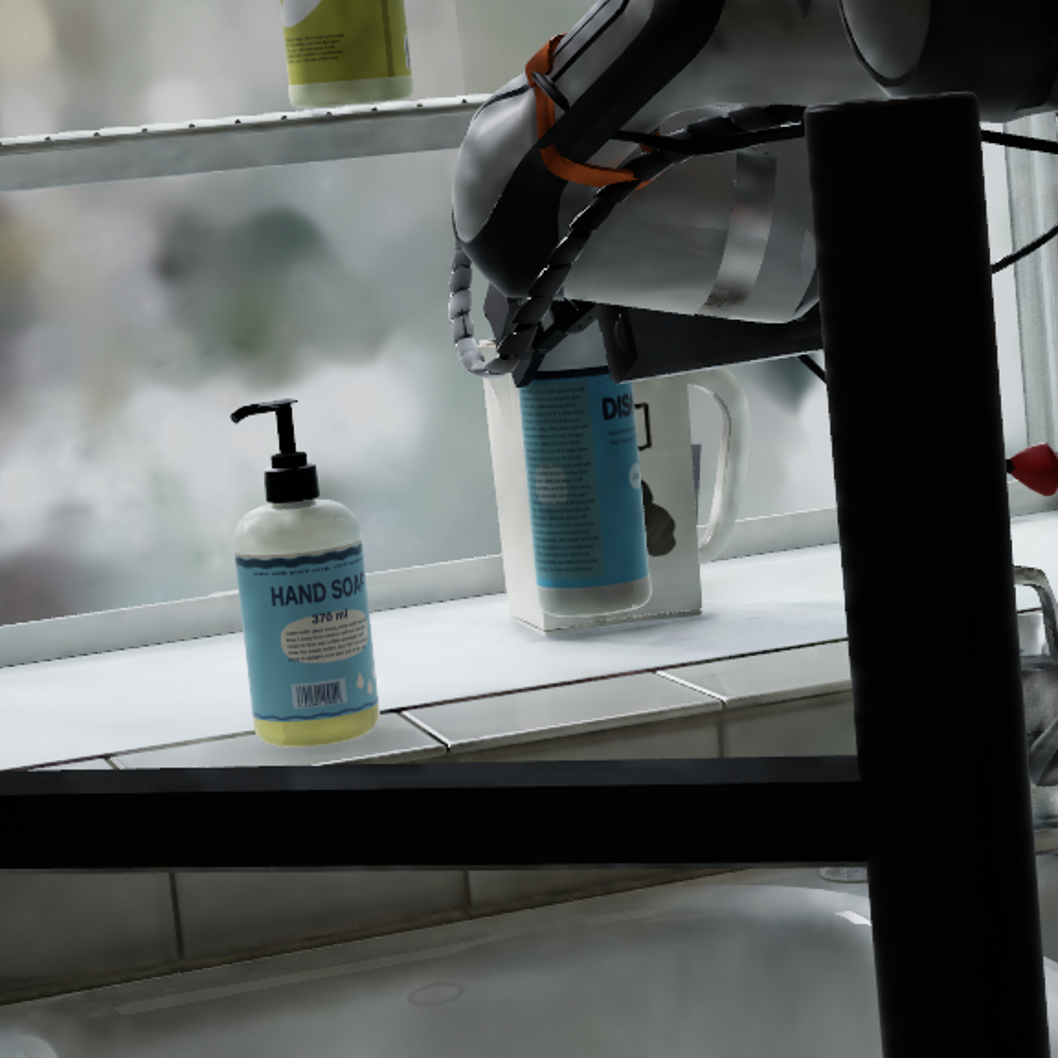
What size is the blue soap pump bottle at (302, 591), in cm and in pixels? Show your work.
Real size: about 12.9 cm
Edge pixels: (293, 501), (319, 745)
Apparent size = sqrt((319 - 293)^2 + (745 - 501)^2) = 245 px
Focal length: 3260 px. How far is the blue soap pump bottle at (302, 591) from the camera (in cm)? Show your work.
Distance from the camera = focal length * real size / apparent size = 3260 * 12.9 / 245 = 171.6 cm
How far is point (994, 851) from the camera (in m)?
0.66
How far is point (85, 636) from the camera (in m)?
2.05
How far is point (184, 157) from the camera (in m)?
1.81
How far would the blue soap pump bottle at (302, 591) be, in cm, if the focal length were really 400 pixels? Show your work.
Distance from the camera = focal length * real size / apparent size = 400 * 12.9 / 245 = 21.1 cm
